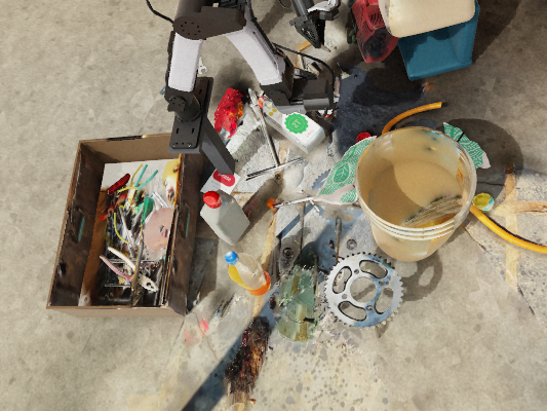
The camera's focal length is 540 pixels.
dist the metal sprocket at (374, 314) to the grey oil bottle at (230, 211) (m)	0.45
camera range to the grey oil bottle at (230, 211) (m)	1.38
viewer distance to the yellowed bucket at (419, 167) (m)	1.32
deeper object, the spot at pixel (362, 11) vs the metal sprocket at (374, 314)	spot at pixel (362, 11)
